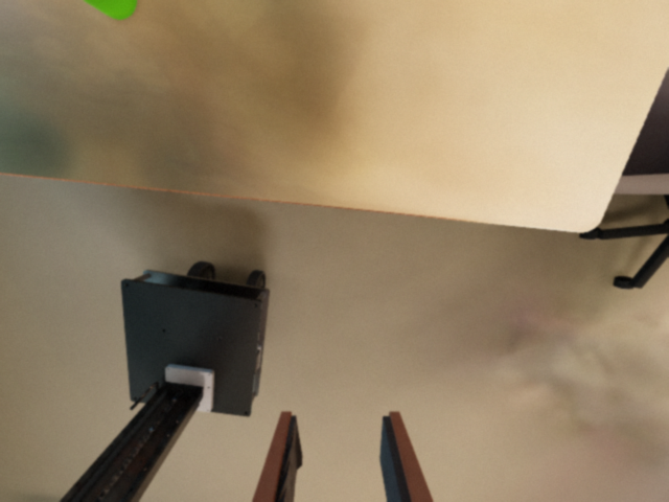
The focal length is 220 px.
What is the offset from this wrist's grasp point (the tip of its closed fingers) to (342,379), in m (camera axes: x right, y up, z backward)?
(0.044, -0.680, -1.224)

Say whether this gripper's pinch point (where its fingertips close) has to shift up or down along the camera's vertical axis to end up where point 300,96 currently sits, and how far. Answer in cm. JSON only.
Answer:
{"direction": "up", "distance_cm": 29.0}

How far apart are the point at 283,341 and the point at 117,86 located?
1.202 meters

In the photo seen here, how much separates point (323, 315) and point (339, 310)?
0.091 m

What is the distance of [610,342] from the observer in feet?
4.125

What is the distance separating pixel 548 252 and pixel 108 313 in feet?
7.638

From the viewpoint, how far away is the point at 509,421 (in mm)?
1410

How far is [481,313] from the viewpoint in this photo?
1208 millimetres

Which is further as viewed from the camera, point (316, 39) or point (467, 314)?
point (467, 314)

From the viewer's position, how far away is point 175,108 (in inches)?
12.03

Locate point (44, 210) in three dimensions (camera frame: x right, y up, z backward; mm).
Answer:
(-1385, 192, -1061)

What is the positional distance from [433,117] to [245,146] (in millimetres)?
268

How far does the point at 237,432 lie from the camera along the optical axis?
1429 mm

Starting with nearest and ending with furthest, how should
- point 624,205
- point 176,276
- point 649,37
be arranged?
point 649,37 < point 176,276 < point 624,205

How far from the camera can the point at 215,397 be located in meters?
0.866

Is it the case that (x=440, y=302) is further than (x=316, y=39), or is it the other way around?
(x=440, y=302)

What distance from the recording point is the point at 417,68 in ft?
0.964

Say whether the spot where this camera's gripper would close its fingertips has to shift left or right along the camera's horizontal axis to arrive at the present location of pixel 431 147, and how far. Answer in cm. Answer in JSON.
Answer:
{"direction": "right", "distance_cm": 13.6}

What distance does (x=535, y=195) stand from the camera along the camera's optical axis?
0.336 m

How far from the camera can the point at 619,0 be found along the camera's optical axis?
0.276 metres

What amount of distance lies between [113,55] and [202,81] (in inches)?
4.52

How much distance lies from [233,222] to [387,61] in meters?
0.969

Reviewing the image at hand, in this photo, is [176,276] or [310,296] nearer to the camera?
[176,276]

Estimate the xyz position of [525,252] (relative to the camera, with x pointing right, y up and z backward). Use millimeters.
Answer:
(961, -8, -1119)

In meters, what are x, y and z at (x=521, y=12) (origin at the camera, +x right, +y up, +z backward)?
(0.234, 0.299, -0.278)

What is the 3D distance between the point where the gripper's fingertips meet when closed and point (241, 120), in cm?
36.3

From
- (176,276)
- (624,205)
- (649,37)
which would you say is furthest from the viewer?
(624,205)
